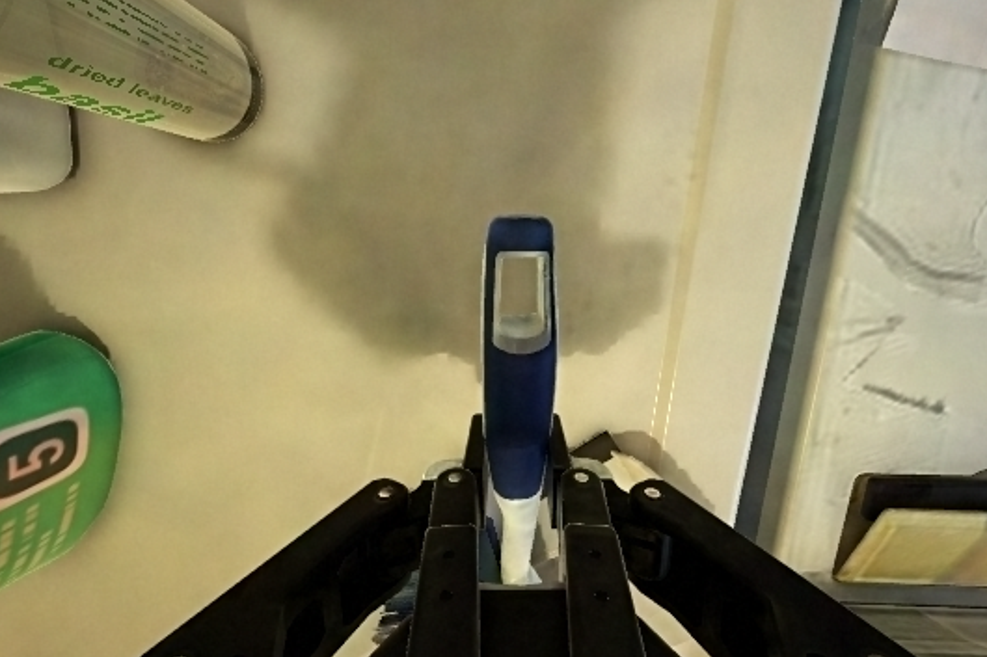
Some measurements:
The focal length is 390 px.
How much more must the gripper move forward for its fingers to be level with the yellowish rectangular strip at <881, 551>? Still 10.2cm.
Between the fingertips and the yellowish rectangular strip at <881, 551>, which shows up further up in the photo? In the photo, the fingertips appear further up.
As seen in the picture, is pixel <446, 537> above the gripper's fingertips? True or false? False.
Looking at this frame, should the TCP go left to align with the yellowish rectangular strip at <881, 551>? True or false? False
